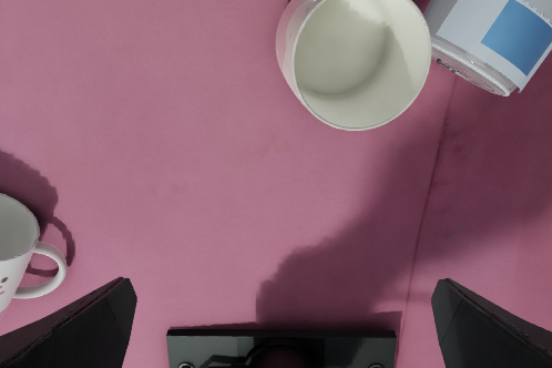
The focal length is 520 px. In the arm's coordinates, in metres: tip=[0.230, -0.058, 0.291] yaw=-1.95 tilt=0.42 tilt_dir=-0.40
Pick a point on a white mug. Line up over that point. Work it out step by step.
White mug: at (333, 64)
Going straight down, the gripper lands at: (284, 86)
Gap right in the image ≈ 0.036 m
Gap up in the image ≈ 0.017 m
Image right, in the arm's axes = (cos(yaw), sin(yaw)) = (cos(-1.95), sin(-1.95)) = (-0.370, -0.929)
Image up, in the arm's axes = (-sin(yaw), cos(yaw)) = (0.929, -0.370)
Move = gap right × image right + gap up × image up = 0.036 × (-0.370, -0.929) + 0.017 × (0.929, -0.370) = (0.002, -0.040) m
New position = tip + move = (0.230, -0.058) + (0.002, -0.040) = (0.232, -0.098) m
Length of the move = √(0.002² + (-0.040)²) = 0.040 m
Already lined up (within 0.02 m)? 0.040 ≥ 0.02, so no
